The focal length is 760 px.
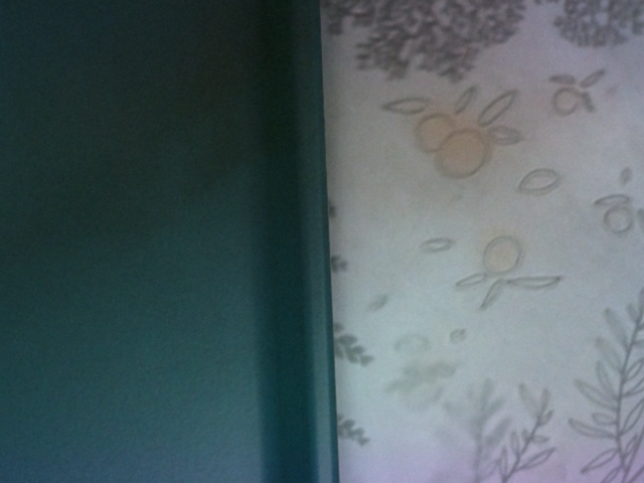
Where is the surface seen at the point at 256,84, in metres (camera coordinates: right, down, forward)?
(-0.013, -0.032, 0.154)

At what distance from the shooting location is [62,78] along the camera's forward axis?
0.151 metres

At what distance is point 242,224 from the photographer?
15.7cm

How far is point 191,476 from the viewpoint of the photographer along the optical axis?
0.529ft

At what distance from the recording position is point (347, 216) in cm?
16.2

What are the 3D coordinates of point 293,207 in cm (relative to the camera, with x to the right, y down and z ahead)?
(-0.6, -0.7, 14.8)

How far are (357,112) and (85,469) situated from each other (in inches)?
3.74

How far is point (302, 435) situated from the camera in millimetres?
152

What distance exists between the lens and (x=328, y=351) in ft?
0.487

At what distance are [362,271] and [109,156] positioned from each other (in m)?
0.058

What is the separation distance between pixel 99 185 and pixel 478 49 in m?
0.084

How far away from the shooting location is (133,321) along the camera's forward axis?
157 mm

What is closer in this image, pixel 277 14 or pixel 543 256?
pixel 277 14

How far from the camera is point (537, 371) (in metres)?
0.169

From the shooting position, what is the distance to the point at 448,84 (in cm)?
16.1

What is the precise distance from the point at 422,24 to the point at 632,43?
0.045m

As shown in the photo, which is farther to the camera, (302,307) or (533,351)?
(533,351)

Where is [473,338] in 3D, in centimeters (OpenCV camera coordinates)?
(3.3, 2.1, 16.7)

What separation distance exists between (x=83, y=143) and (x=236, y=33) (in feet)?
0.126

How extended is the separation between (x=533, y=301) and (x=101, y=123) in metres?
0.099
